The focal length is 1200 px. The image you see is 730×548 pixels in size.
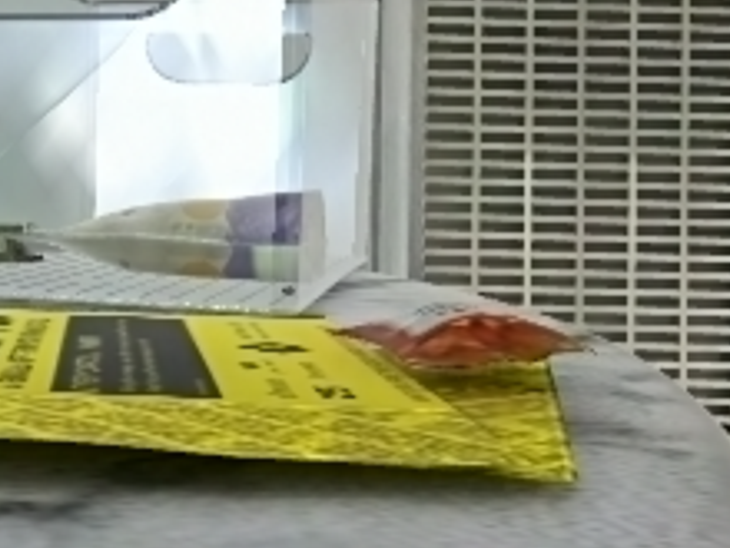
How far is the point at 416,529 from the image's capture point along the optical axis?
14.3 centimetres

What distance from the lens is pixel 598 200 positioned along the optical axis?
132.8 centimetres

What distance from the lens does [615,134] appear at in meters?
1.326

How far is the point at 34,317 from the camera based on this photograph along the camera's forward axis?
27.3 centimetres

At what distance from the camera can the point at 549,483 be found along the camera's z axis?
6.69 inches

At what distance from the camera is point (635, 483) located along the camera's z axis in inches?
6.83

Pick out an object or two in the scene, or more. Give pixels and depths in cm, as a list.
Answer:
- yellow packet (81, 366): 20.8 cm
- red sauce packet (413, 330): 24.1 cm

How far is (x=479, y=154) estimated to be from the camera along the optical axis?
129.4 cm

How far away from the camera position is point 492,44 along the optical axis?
1298 millimetres
